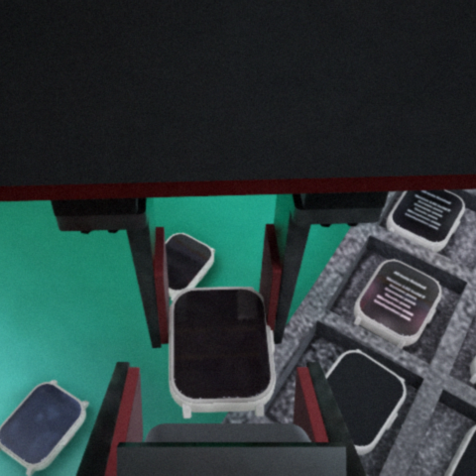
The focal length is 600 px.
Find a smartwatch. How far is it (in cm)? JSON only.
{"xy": [239, 367], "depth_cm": 21.3}
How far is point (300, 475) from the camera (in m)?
0.070
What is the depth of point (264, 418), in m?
0.292
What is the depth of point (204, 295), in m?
0.231
